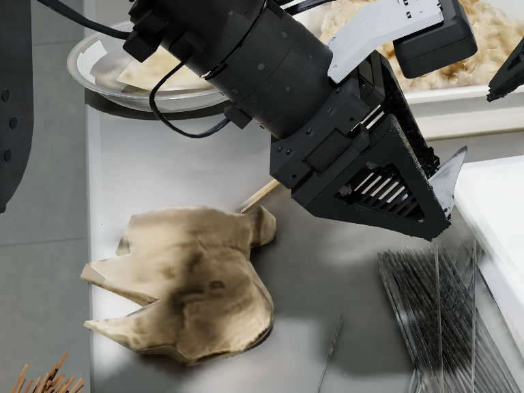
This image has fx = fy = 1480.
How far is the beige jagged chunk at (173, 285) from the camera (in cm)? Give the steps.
True size: about 12.7 cm
Opposite edges: (99, 287), (263, 284)
Size in pixels = sqrt((263 - 99)^2 + (287 - 284)^2) = 164 px
Depth = focal length * true size / size in pixels = 1480 * 12.7 / 164 = 114.6 cm
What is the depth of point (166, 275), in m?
1.097
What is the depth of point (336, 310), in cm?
108.9
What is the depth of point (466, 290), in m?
1.093
